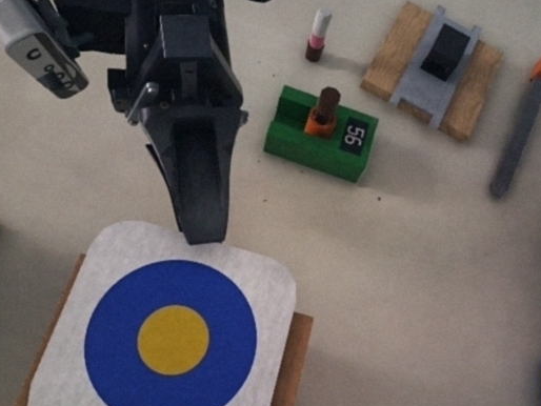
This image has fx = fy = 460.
### How much distance separates the camera from the vial at (317, 32), in inches?
about 17.5 inches

### what's the real distance the point at (1, 307) to the grey bar at (512, 150)
In inches, please.
about 18.6 inches

### From the camera's point of view, is the point at (1, 307) more than 20 inches away?
no

### the point at (4, 238) further from lens than the grey bar at (512, 150)
no

### Straight-line distance, the point at (514, 215) to the green block at (348, 157), in inches?
about 7.2 inches

### What's the camera's distance to the green block at (348, 157), in inches?
about 15.9 inches

### Which is closer: the point at (162, 266), the point at (28, 135)?
the point at (162, 266)

